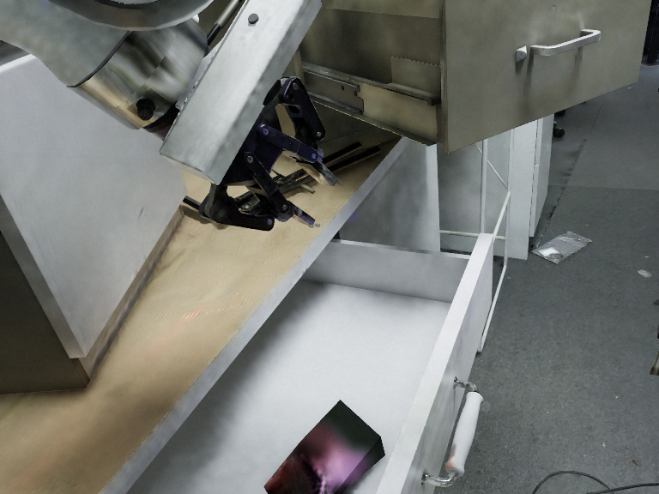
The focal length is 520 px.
The distance from the camera to the plastic bag at <551, 250> comes out to 84.9 inches.
Straight-line distance, the dark purple block at <312, 466> to the plastic bag at <551, 250>: 73.6 inches.
Along the camera's viewing axis, pixel <104, 122> is 23.5 inches out.
As far as I can tell, pixel <651, 341> is 65.8 inches from the camera.
The distance from the camera to the dark purple block at <312, 466> comes out to 21.9 inches.
Looking through the camera, pixel <39, 250> is about 18.2 inches away.
The estimated depth of pixel <171, 336> from the camera is 23.6 inches.
Seen from the camera, pixel <33, 10> lies at a depth of 10.9 inches.
